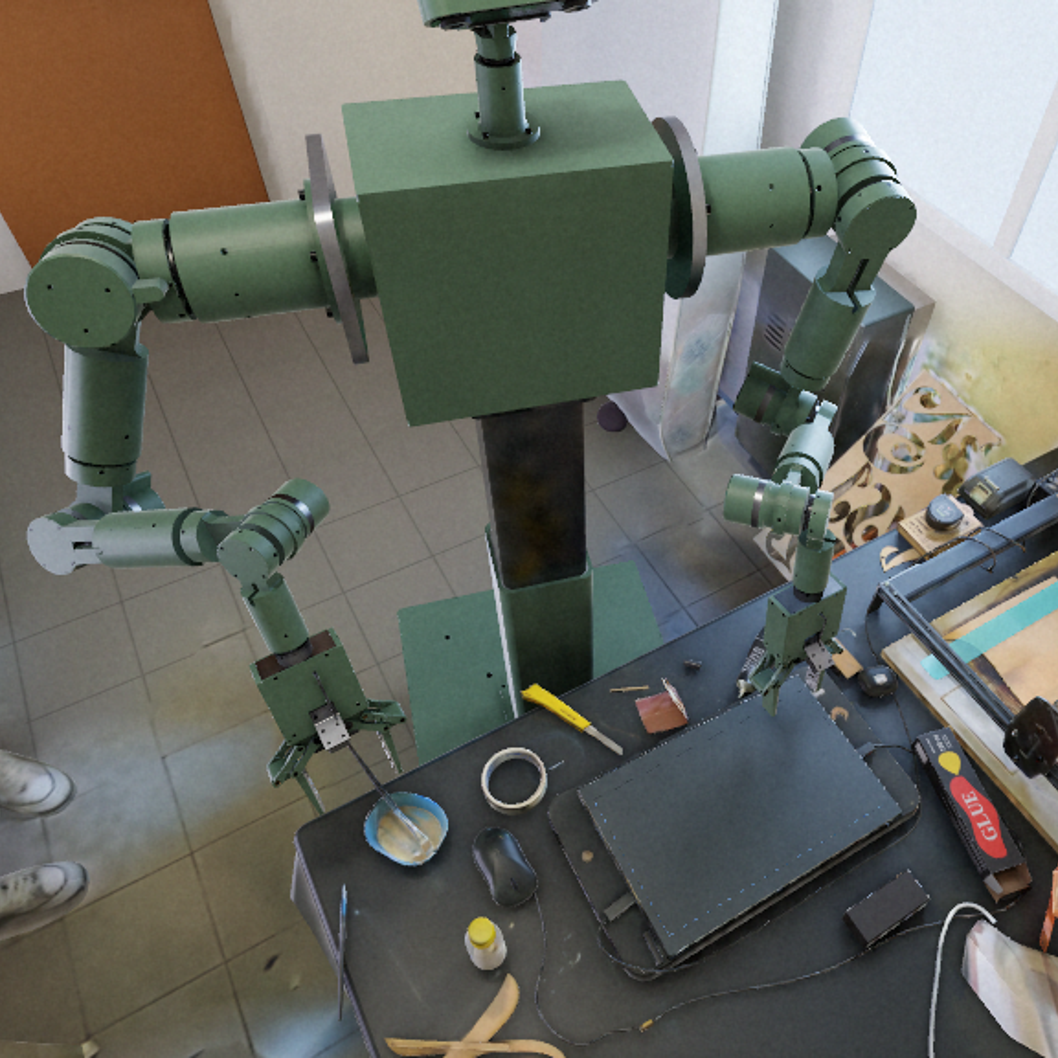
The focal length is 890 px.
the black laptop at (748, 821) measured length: 0.40 metres
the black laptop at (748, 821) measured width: 0.24 metres
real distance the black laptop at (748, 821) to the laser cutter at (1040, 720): 0.41 metres
